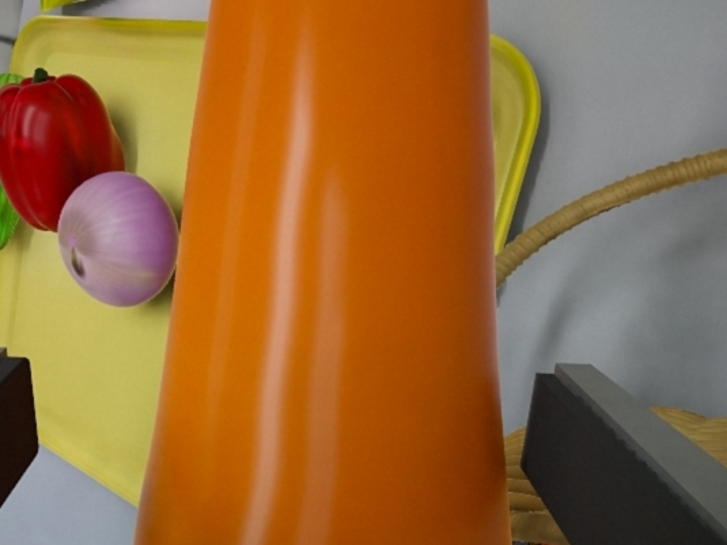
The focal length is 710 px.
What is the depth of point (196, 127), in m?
0.079
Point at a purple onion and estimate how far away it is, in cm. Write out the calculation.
Position in the image: (105, 212)
Edges: (72, 193), (165, 286)
Size in the image = √((165 - 72)² + (286 - 193)²) = 132 px
Actual size ≈ 7.7 cm
Depth = focal length · actual size / size in the image = 710 · 7.7 / 132 = 41.4 cm
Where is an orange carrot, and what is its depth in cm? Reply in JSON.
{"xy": [265, 451], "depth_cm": 6.8}
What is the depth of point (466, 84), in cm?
7.2
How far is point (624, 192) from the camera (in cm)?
23.7
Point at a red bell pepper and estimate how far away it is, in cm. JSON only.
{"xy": [48, 150], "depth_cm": 43.4}
